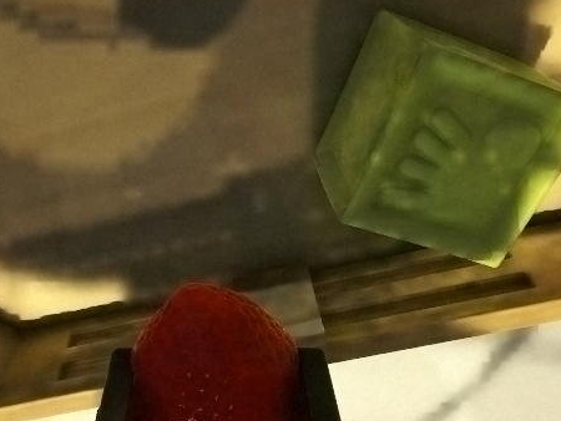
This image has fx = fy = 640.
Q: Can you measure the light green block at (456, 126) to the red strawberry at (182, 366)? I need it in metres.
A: about 0.102m
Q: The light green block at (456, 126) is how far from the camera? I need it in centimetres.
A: about 18.5cm
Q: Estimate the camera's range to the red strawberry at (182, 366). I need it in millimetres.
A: about 136mm
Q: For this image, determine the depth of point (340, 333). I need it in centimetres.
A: about 22.2cm
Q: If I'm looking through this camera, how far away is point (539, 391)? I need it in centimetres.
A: about 30.7cm
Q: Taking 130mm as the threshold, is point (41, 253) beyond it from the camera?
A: yes
